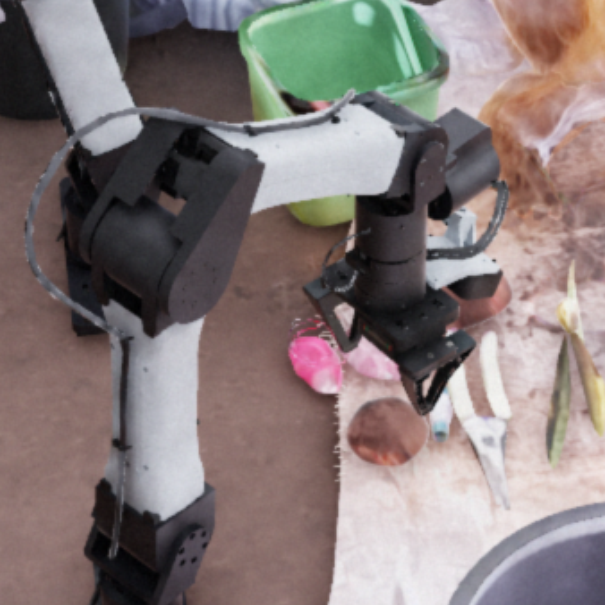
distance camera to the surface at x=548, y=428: 234 centimetres.
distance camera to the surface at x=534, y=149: 251 centimetres.
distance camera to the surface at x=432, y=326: 220 centimetres.
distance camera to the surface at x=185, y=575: 212 centimetres.
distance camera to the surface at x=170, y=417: 203 centimetres.
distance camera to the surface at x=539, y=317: 246 centimetres.
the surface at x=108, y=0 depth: 260 centimetres.
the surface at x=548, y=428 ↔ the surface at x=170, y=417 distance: 44 centimetres.
